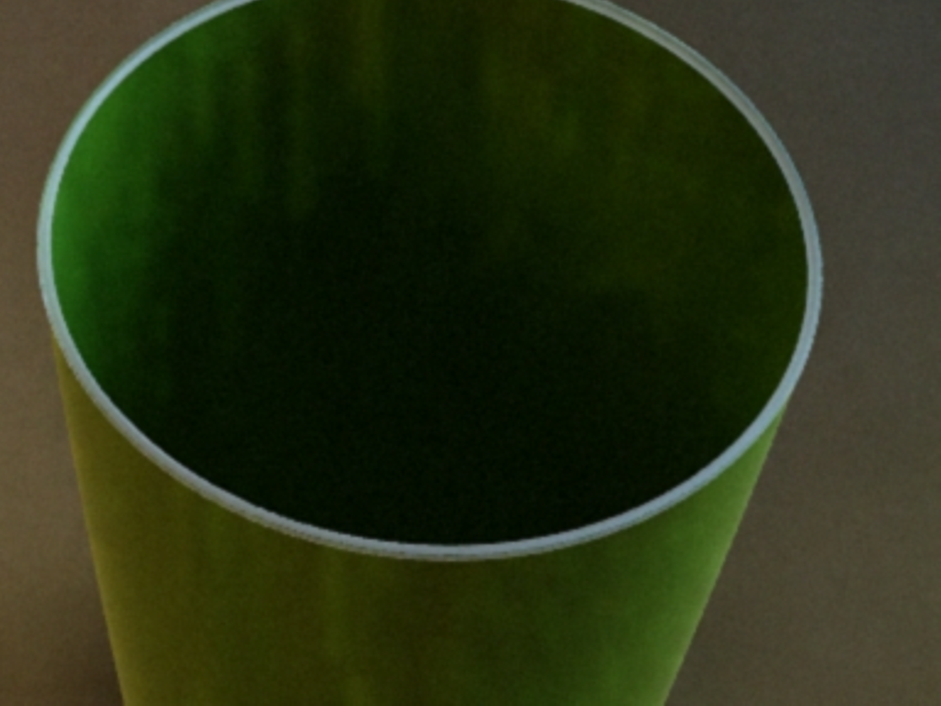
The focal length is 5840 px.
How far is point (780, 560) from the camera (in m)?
0.664
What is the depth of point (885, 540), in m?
0.666
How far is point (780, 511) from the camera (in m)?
0.669
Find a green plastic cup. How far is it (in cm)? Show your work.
Position in the image: (547, 310)
Edges: (52, 333), (816, 333)
Size in pixels = 816 − 52 = 764 px
Physical size ≈ 7.8 cm
Distance from the camera = focal length × physical size ÷ size in pixels = 5840 × 7.8 ÷ 764 = 59.6 cm
